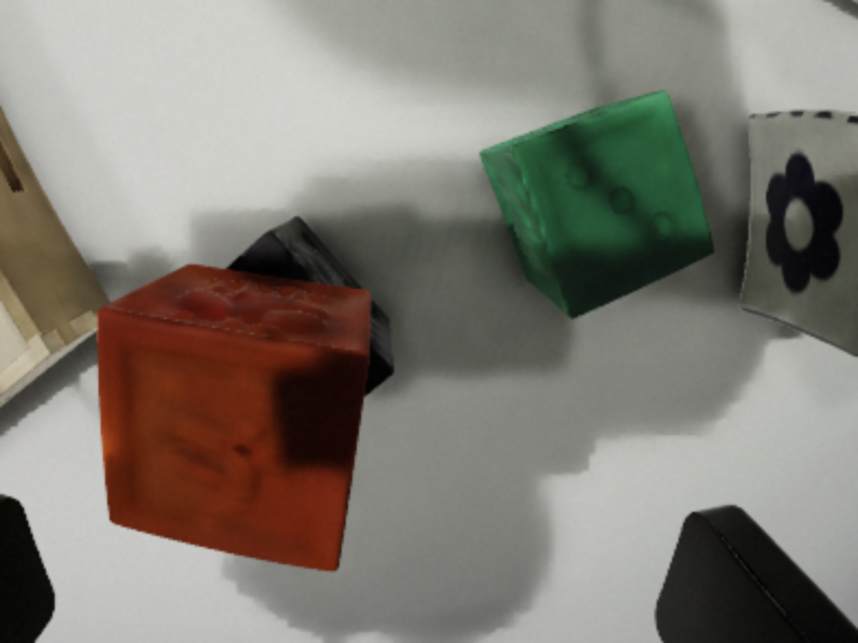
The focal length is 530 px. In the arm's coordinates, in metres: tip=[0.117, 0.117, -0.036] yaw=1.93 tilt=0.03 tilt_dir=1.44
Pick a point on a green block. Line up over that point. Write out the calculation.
Green block: at (576, 237)
Spot straight below the gripper: (358, 434)
Gap right in the image ≈ 0.061 m
Gap up in the image ≈ 0.031 m
Image right, in the arm's axes = (cos(yaw), sin(yaw)) = (cos(1.93), sin(1.93)) = (-0.352, 0.936)
Image up, in the arm's axes = (-sin(yaw), cos(yaw)) = (-0.936, -0.352)
Move = gap right × image right + gap up × image up = 0.061 × (-0.352, 0.936) + 0.031 × (-0.936, -0.352) = (-0.050, 0.046) m
Goal = tip + move = (0.117, 0.117) + (-0.050, 0.046) = (0.067, 0.163) m
Distance to move = √((-0.050)² + 0.046²) = 0.068 m
Lined up to begin with (within 0.02 m)? 0.068 ≥ 0.02, so no
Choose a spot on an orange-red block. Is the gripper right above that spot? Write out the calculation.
Orange-red block: at (217, 410)
Spot straight below the gripper: (358, 434)
Gap right in the image ≈ -0.028 m
Gap up in the image ≈ 0.003 m
Image right, in the arm's axes = (cos(yaw), sin(yaw)) = (cos(1.93), sin(1.93)) = (-0.352, 0.936)
Image up, in the arm's axes = (-sin(yaw), cos(yaw)) = (-0.936, -0.352)
Move = gap right × image right + gap up × image up = -0.028 × (-0.352, 0.936) + 0.003 × (-0.936, -0.352) = (0.007, -0.027) m
Goal = tip + move = (0.117, 0.117) + (0.007, -0.027) = (0.124, 0.090) m
Distance to move = √(0.007² + (-0.027)²) = 0.028 m
Lined up (within 0.02 m)? 0.028 ≥ 0.02, so no
